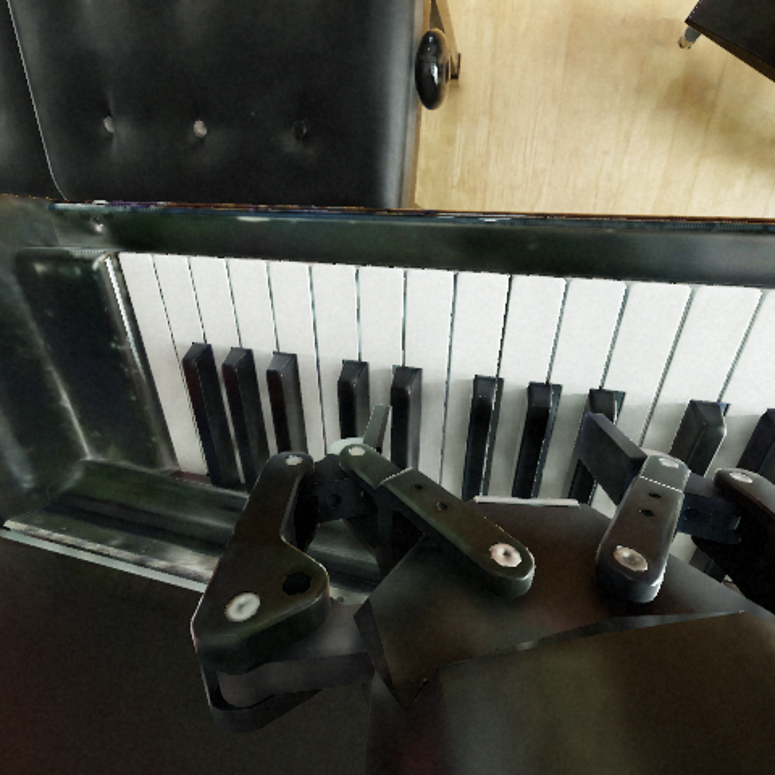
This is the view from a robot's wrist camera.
- How far in front of the end effector tip, along its axis, is the white piano key near <477, 304>?
- 0.9 cm
- To grab pixel <268, 317>, do I steer left or right?
Options: left | right
- left
- How far must the end effector move forward until its tips are level with pixel <268, 317>?
Options: 3.4 cm | 2.1 cm | 1.3 cm
- 3.4 cm
- Does pixel <436, 357> lie closer than 6.3 cm to the tips of the claw?
Options: Yes | No
- Yes
- In the wrist camera's image, what's the vertical gap between the white piano key near <477, 304> and the gripper's pointing direction?
Options: up 5.2 cm | down 5.2 cm
- up 5.2 cm
- Gripper-to-pixel <89, 367> alignment offset, please.
Options: right 23.8 cm / up 0.6 cm | left 23.8 cm / up 0.6 cm
- left 23.8 cm / up 0.6 cm
- find the forward offset of pixel <89, 367> from the fingertips along the tool axis
Options: 3.7 cm | 9.1 cm | 5.8 cm
- 5.8 cm
